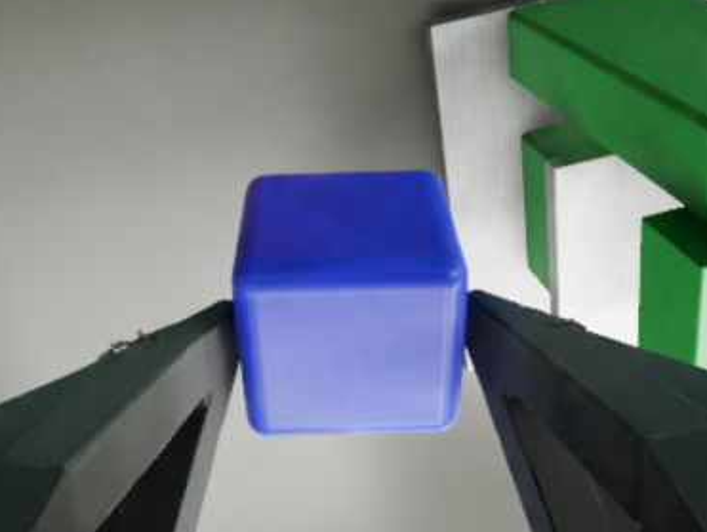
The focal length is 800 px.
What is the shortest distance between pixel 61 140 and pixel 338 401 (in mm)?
208

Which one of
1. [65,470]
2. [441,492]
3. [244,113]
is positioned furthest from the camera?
[441,492]

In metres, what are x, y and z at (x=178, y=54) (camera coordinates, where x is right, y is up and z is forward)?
(-0.067, 0.081, 0.301)

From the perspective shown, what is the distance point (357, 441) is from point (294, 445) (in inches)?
1.31

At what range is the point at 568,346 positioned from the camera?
0.120 metres

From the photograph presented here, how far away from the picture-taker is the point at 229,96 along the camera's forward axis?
1.029 ft

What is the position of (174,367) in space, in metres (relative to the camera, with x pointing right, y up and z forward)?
(-0.027, -0.015, 0.121)

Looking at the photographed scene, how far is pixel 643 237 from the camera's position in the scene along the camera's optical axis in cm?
22.6

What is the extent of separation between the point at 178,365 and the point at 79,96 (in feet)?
0.691

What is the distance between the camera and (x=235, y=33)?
0.302 meters

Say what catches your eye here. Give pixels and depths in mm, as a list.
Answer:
- blue block [330, 344]: 141 mm

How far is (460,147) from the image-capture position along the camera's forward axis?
0.338 meters

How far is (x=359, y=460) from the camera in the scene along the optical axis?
1.393 ft

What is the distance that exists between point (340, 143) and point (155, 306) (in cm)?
10.9

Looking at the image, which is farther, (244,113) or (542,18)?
(244,113)

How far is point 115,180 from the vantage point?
0.320 metres

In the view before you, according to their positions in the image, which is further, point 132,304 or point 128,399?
point 132,304

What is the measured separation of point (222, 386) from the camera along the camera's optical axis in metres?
0.148
